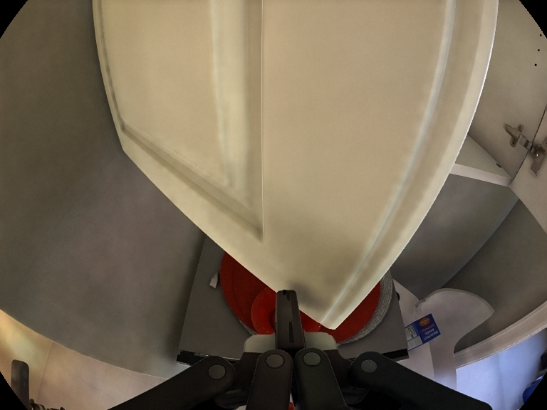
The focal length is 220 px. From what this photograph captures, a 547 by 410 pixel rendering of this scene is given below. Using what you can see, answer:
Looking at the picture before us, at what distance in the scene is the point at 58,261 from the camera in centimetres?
16.4

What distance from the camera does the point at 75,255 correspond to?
0.637ft

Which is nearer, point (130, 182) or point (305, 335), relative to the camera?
point (305, 335)

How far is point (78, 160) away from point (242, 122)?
0.26 metres

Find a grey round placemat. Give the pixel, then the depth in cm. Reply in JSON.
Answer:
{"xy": [385, 300], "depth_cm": 48.0}

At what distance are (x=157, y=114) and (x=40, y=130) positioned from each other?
17.4cm

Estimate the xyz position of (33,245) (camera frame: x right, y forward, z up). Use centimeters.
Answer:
(-25.1, 12.8, -4.3)

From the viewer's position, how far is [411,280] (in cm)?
106.9

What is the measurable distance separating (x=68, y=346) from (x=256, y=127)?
33.7 cm

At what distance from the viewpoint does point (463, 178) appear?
580 mm

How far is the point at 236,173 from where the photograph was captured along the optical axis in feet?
0.30

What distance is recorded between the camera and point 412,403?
0.04 metres

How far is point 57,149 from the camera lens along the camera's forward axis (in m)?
0.16

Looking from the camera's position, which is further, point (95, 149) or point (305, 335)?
point (95, 149)

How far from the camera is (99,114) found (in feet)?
0.70

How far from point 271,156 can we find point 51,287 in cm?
28.8

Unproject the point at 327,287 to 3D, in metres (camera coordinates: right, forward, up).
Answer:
(0.022, 0.086, -0.035)

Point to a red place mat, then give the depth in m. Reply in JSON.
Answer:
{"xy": [226, 269], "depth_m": 0.546}

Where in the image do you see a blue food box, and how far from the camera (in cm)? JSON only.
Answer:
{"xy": [423, 329], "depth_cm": 55.0}

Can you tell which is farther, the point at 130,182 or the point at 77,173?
the point at 130,182
